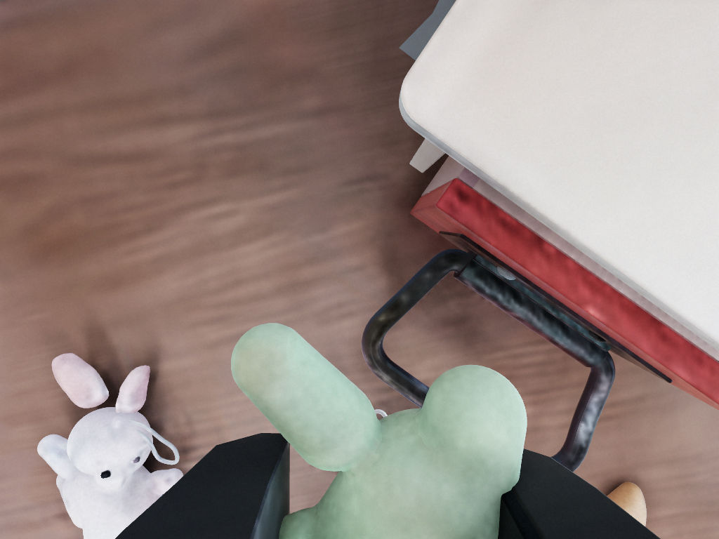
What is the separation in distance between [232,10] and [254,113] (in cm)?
4.6

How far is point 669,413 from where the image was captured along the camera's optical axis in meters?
0.209

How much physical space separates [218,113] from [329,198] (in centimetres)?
6.4

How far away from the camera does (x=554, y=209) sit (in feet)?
0.336

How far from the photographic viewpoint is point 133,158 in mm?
202

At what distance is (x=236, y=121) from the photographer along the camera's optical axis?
0.652 ft

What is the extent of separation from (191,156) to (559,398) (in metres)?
0.210

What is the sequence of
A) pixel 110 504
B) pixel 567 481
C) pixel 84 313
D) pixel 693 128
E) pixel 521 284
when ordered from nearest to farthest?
pixel 567 481, pixel 693 128, pixel 521 284, pixel 110 504, pixel 84 313

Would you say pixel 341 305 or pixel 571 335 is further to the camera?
pixel 341 305

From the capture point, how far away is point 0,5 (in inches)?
7.72

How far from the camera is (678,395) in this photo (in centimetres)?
20.8

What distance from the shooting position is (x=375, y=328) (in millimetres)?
161

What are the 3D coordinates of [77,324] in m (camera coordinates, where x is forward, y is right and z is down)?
(0.212, -0.139, 0.027)

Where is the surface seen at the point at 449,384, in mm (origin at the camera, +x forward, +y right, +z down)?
(59, 12, 16)

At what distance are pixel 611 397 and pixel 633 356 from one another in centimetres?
8.3

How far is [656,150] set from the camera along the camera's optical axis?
0.100 metres

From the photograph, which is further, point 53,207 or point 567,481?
point 53,207
